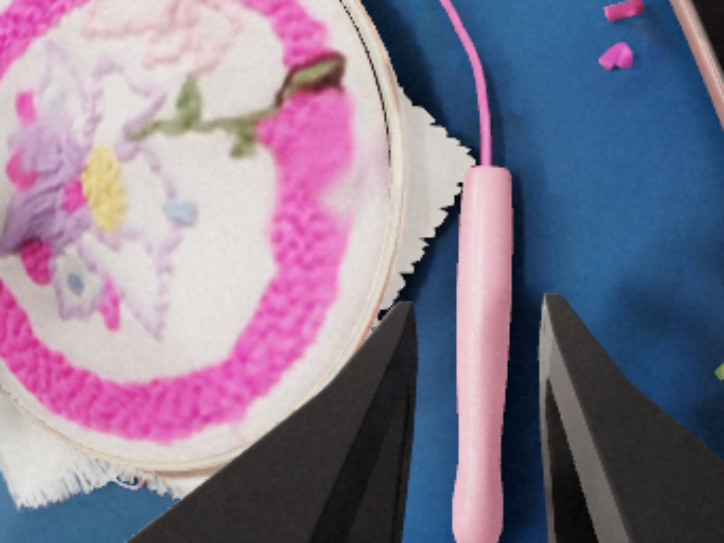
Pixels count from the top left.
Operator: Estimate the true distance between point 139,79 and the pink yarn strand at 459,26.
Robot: ~0.088 m
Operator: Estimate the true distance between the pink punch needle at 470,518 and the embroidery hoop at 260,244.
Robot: ~0.087 m
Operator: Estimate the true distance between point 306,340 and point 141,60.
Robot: ~0.086 m
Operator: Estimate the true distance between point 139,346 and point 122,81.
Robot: ~0.072 m
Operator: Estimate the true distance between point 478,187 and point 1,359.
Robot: ~0.153 m
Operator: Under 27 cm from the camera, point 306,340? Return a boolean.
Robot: true
